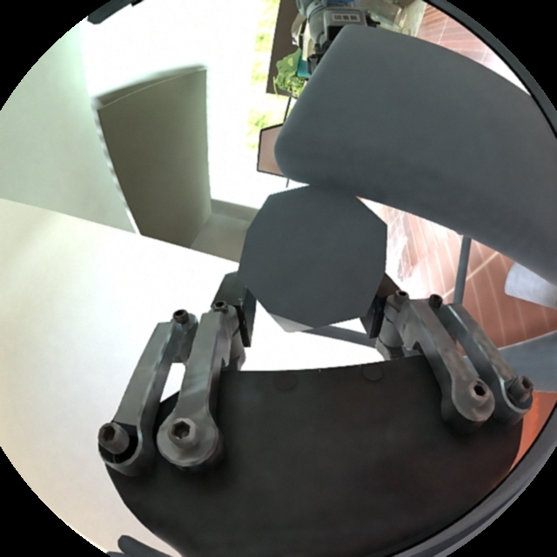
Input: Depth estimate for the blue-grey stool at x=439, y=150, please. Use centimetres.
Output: 5.4 centimetres
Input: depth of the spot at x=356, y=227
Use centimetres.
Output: 6.9 centimetres
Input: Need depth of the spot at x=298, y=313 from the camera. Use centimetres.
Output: 6.7 centimetres
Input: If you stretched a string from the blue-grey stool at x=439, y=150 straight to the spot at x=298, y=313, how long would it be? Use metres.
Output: 0.074 metres
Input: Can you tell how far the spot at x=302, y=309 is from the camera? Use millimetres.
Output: 67 millimetres
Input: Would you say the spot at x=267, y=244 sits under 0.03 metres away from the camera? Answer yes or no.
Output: no
